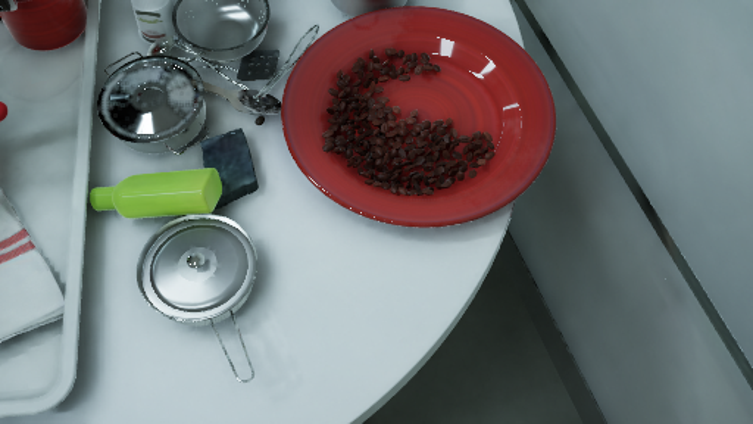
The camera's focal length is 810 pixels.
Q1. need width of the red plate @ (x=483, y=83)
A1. 0.259 m

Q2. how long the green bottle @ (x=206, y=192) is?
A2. 0.118 m

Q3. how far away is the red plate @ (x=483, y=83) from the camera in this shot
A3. 0.810 m

